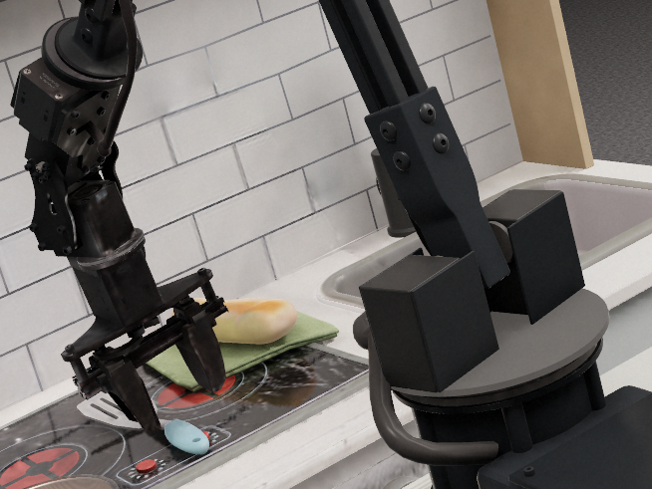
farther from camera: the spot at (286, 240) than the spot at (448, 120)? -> yep
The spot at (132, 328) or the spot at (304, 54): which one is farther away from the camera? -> the spot at (304, 54)
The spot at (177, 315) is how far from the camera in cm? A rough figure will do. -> approx. 93 centimetres
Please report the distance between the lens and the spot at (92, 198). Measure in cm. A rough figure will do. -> approx. 88 centimetres
